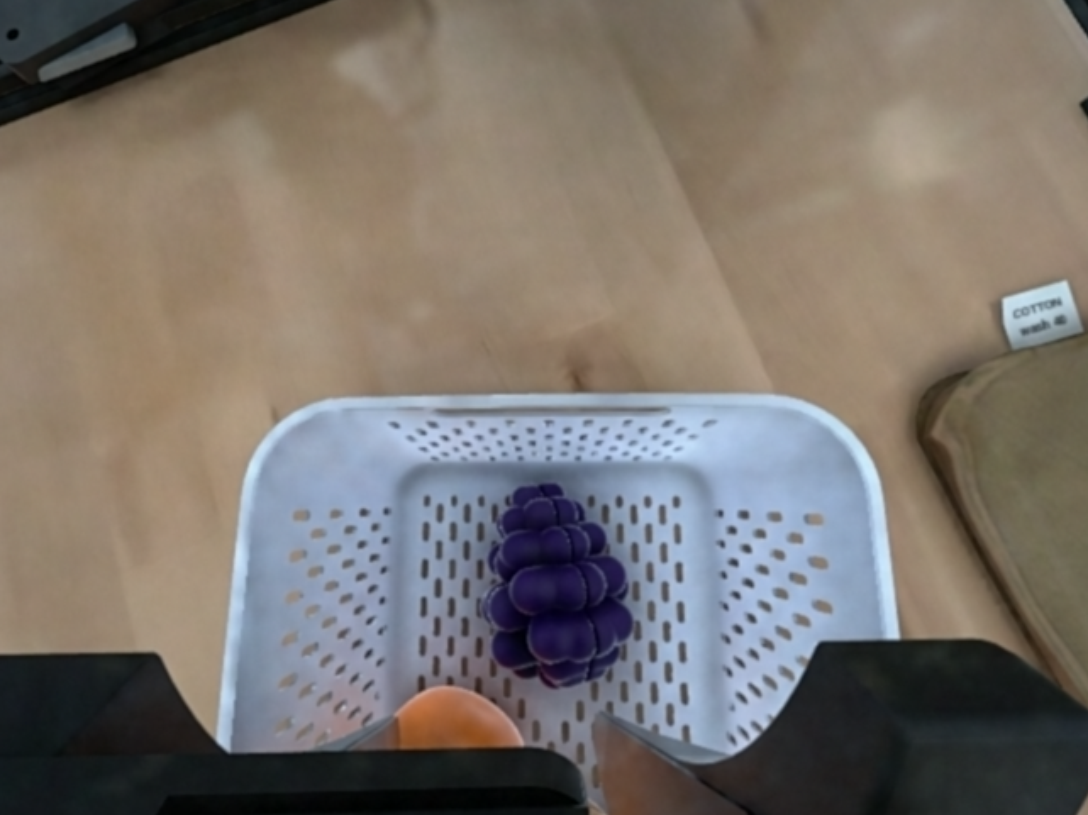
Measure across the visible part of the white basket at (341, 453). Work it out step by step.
Actual size: about 15.4 cm
Edges: (230, 604), (896, 604)
Size in pixels = 896 - 230 = 666 px
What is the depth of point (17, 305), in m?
0.23
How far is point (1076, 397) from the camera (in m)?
0.17
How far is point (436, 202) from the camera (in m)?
0.22
